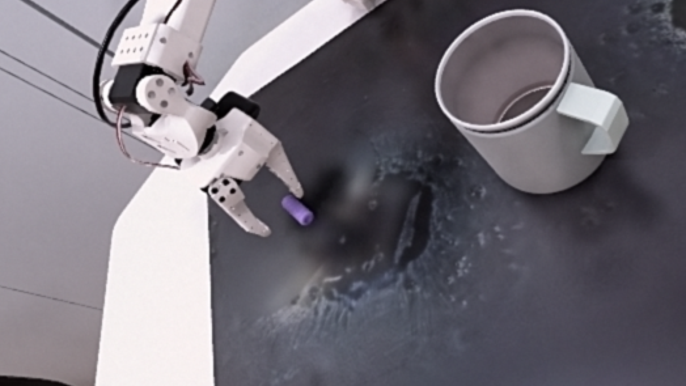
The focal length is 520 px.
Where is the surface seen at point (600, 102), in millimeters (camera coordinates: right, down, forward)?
(141, -49, 265)

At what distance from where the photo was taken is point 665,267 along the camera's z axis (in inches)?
11.54

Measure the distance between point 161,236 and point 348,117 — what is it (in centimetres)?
26.1

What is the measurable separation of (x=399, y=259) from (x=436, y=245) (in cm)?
3.3

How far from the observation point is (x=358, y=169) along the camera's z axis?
18.80 inches

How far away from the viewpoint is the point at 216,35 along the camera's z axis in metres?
0.762

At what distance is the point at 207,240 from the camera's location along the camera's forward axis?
0.568m

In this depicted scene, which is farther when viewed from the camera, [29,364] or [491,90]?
[29,364]

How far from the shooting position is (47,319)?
51.50 inches

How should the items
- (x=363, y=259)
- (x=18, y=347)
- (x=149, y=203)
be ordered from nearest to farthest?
(x=363, y=259), (x=149, y=203), (x=18, y=347)

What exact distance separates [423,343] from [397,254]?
72 millimetres

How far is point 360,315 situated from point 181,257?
248 millimetres

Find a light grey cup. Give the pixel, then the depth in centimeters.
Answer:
[512, 55], 34.9 centimeters

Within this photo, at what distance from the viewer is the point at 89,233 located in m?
1.081

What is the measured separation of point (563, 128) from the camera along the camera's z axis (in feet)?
0.969

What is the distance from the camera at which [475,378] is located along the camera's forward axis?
1.120ft

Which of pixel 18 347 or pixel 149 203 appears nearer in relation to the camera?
pixel 149 203

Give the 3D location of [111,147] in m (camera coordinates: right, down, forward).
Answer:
(-0.368, -0.080, 0.907)
